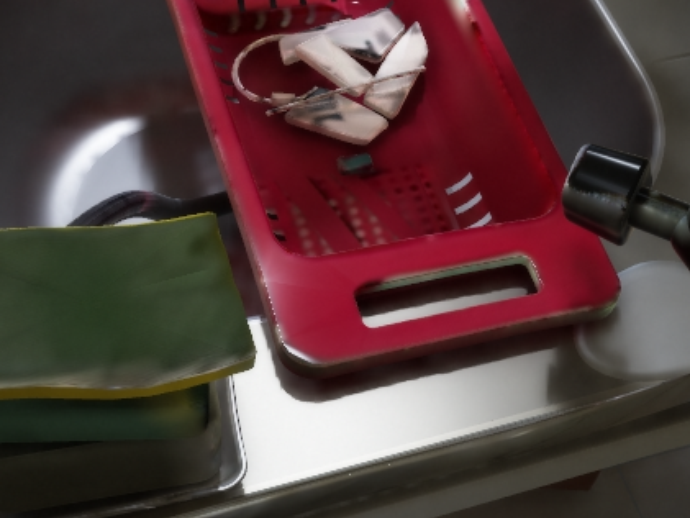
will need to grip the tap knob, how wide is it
3.4 centimeters
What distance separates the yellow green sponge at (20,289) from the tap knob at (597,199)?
26.6 centimeters
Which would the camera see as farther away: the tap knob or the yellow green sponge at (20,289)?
the tap knob
